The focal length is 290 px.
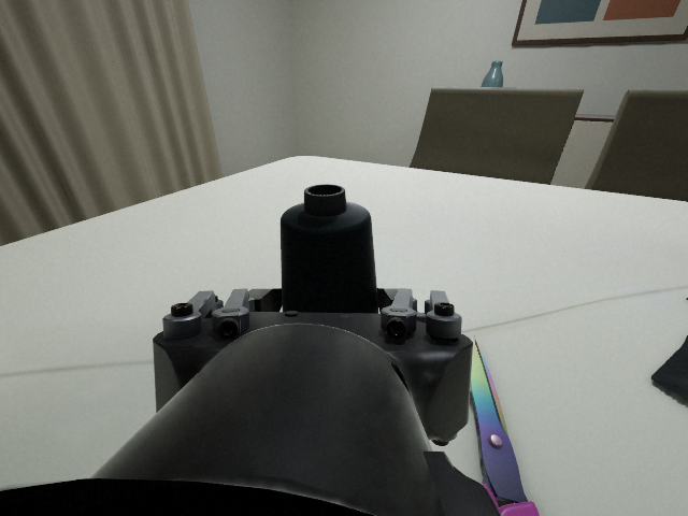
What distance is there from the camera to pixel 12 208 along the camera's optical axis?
4.372 ft

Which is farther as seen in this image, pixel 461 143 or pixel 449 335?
pixel 461 143

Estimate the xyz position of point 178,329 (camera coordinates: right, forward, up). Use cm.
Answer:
(-4.6, 8.0, -2.0)

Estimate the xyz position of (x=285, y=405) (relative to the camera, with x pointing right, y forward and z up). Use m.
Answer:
(-0.006, 0.031, -0.016)

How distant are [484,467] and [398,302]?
0.151 metres

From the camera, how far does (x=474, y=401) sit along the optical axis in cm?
21.2

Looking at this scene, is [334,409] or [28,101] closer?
[334,409]

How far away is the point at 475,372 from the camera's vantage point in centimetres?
23.4

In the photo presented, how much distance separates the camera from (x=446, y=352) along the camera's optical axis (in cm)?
7.6

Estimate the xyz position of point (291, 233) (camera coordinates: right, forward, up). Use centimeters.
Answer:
(-2.6, 14.5, 1.2)

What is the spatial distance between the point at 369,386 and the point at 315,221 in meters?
0.112

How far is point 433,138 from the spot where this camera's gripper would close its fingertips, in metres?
1.041

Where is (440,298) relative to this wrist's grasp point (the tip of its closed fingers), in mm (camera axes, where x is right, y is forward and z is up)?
(44, -96, 9)

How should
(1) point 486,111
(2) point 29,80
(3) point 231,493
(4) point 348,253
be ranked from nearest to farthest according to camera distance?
(3) point 231,493, (4) point 348,253, (1) point 486,111, (2) point 29,80

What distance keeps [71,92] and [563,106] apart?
212.3 cm

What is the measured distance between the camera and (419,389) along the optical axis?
0.067 meters

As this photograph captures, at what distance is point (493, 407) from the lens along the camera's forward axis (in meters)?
0.208

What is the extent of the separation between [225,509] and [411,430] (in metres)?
0.054

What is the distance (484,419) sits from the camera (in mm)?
200

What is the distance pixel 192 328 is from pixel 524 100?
120.1 cm

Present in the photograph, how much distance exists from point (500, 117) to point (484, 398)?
105.4cm

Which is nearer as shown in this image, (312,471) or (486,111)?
(312,471)

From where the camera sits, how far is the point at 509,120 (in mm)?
972

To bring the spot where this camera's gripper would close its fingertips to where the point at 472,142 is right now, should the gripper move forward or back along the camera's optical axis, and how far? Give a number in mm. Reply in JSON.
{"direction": "forward", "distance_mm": 822}

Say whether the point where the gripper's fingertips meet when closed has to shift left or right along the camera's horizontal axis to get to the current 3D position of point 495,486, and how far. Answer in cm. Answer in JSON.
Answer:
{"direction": "right", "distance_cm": 9.6}

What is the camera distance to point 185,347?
7.6 cm

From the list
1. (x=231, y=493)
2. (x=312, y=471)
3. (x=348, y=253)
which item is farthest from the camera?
(x=348, y=253)
